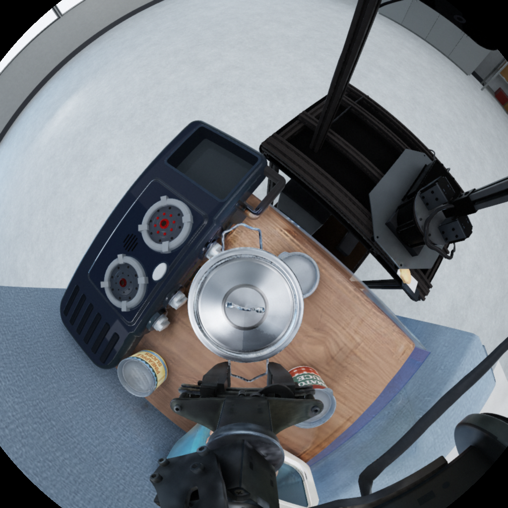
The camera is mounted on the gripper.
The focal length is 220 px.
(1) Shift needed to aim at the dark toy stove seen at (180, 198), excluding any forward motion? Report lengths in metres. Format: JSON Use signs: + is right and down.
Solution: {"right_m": -0.104, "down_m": -0.207}
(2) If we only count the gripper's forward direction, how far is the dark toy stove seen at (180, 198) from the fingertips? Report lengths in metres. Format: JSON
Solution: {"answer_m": 0.098}
